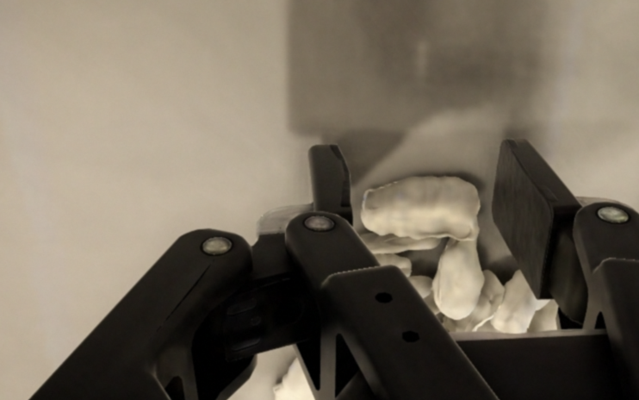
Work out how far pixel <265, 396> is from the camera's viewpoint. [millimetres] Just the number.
215
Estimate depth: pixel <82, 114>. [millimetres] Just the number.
170
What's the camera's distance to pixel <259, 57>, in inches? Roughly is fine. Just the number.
7
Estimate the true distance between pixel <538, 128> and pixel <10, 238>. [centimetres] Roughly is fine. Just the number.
14
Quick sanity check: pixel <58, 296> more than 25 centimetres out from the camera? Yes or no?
no
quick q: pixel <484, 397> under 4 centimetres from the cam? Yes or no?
no
